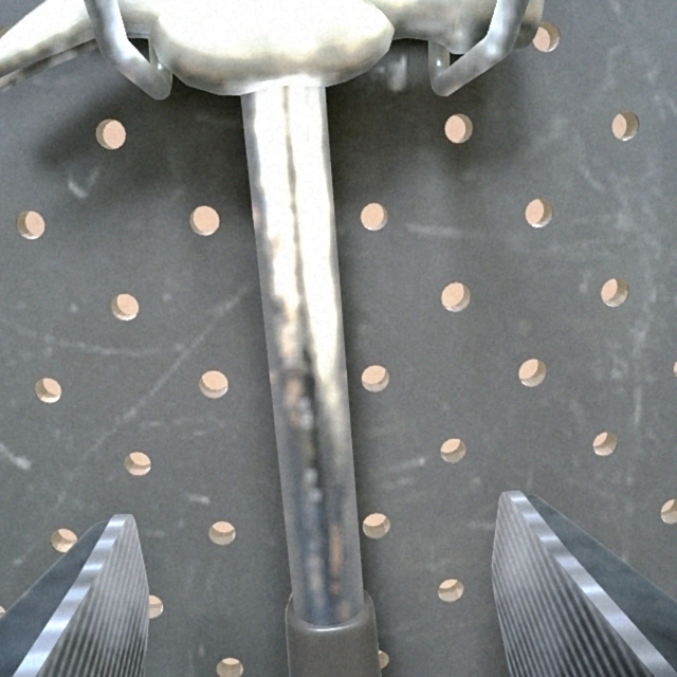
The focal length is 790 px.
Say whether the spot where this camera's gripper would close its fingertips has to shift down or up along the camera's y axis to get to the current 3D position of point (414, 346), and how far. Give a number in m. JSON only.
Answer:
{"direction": "up", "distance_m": 0.025}

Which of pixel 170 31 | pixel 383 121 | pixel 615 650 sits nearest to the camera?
pixel 615 650

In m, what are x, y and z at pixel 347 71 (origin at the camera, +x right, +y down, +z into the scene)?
(0.001, -0.032, 0.096)

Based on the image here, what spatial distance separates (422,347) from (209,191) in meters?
0.040

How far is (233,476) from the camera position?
12.7 cm

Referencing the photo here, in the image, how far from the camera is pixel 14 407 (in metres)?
0.122

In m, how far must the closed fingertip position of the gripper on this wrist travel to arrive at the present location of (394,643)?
0.047

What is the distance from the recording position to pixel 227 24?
9.2cm

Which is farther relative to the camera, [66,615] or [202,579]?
[202,579]

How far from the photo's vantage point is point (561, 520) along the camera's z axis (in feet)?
0.286

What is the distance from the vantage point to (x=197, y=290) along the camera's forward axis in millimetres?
120

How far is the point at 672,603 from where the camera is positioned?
0.069m

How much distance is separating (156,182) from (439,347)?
5.0 centimetres

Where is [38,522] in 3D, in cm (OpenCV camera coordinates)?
(-4.8, 2.9, 12.7)

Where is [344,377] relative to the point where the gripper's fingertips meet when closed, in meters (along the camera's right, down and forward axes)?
(0.003, -0.021, 0.010)

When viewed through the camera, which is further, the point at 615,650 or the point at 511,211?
the point at 511,211

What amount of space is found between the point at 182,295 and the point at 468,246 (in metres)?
0.044

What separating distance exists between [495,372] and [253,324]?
0.039m

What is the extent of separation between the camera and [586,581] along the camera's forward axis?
0.237 ft

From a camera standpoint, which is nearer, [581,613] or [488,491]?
[581,613]

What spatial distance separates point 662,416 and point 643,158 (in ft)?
0.138

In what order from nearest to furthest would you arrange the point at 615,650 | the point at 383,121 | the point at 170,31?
the point at 615,650
the point at 170,31
the point at 383,121

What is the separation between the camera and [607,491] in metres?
0.132

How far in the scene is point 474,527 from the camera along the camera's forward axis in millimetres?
132

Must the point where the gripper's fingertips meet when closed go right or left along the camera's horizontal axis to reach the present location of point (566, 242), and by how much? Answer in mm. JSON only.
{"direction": "right", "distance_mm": 37}

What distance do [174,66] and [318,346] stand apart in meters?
0.039

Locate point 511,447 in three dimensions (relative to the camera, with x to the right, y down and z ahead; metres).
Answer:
(0.028, 0.018, 0.129)
